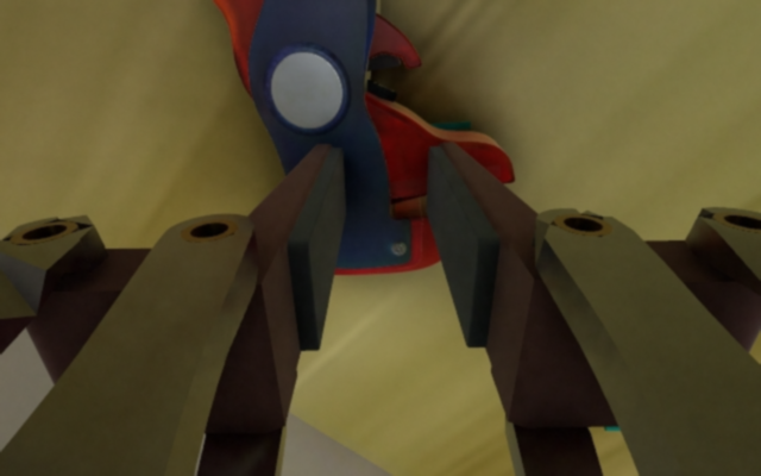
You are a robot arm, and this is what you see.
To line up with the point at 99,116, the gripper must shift left.
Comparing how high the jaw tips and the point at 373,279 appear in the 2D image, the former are higher.
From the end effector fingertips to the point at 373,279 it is 5.4 centimetres.
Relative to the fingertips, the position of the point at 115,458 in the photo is lower.
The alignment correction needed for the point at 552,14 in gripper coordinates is 4.7 centimetres right and 4.2 centimetres up.
